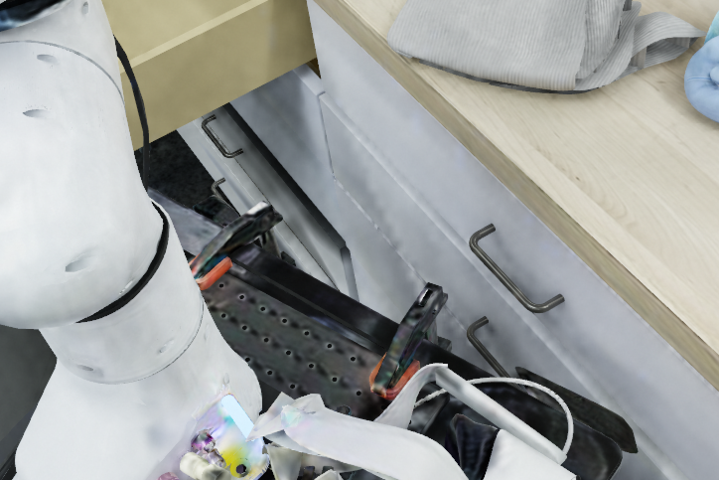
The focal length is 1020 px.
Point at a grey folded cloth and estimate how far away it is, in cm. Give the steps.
Pixel: (539, 32)
Edge pixels: (403, 6), (696, 39)
Span in the image = √((696 − 403)² + (39 − 6)²) = 295 px
Actual span ≈ 25.6 cm
Depth = focal length × actual span ÷ span in the image = 1020 × 25.6 ÷ 295 = 88.5 cm
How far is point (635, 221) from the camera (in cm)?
78.8
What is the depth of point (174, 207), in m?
1.041
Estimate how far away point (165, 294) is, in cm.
65.3
